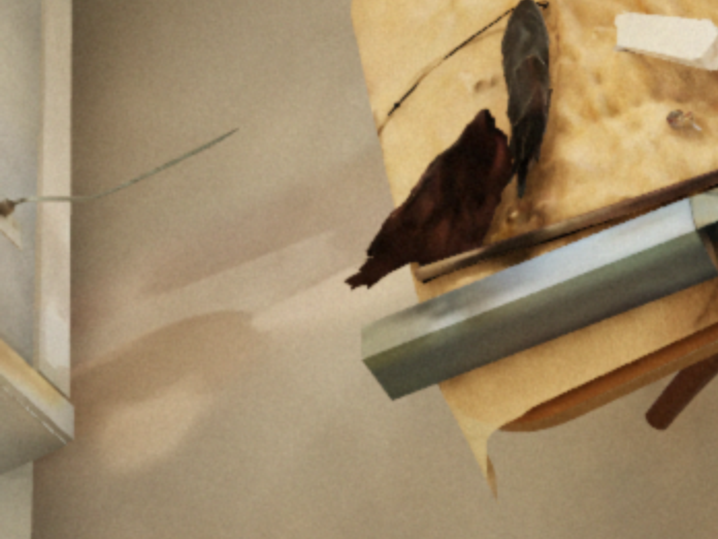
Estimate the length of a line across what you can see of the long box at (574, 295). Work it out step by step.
Actual size: about 9.7 cm
Edges: (557, 249), (586, 325)
Size in the image = sqrt((586 - 557)^2 + (325 - 249)^2) = 81 px
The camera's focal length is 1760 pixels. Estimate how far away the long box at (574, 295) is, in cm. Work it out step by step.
Depth = focal length * actual size / size in the image = 1760 * 9.7 / 81 = 210.8 cm
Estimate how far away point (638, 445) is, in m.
2.902
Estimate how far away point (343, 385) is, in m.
3.265
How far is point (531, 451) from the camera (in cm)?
298.7
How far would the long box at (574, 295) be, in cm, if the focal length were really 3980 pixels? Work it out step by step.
Depth = focal length * actual size / size in the image = 3980 * 9.7 / 81 = 476.6 cm
